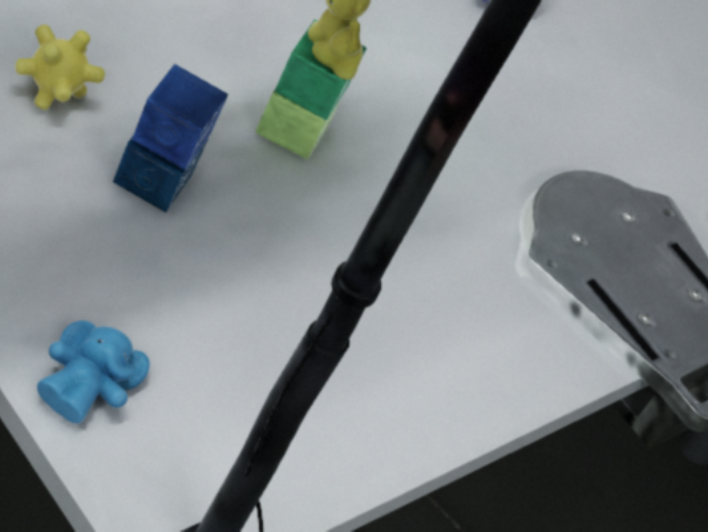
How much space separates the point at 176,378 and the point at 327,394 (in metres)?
0.130

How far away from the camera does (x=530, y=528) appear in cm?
253.4

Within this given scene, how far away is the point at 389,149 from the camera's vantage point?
193.9 cm

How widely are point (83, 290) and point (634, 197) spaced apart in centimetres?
55.9

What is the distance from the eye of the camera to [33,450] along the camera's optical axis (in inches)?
63.68

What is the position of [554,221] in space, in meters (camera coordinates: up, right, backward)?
(0.041, 0.185, -1.920)

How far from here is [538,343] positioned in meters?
1.848

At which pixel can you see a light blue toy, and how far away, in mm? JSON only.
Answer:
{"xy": [71, 387], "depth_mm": 1624}

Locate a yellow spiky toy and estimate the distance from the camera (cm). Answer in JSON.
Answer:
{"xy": [65, 68], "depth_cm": 179.8}

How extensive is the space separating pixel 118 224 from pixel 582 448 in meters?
1.030

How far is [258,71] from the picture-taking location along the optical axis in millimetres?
1947

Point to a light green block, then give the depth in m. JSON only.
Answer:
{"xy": [308, 129], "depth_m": 1.870}

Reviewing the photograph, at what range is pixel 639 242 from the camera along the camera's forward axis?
6.364ft

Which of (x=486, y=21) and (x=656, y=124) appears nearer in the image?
(x=486, y=21)

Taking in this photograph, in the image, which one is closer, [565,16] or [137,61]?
[137,61]

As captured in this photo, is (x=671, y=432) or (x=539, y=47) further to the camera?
(x=539, y=47)

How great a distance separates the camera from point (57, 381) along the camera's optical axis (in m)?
1.618

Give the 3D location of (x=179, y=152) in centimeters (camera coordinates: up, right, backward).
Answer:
(9.6, -14.6, -175.3)

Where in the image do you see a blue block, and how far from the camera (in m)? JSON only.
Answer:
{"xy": [174, 121], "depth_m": 1.733}

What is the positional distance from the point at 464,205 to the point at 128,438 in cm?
44.2

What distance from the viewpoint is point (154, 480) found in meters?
1.624

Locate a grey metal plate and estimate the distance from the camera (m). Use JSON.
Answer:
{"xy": [698, 353], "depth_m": 1.875}
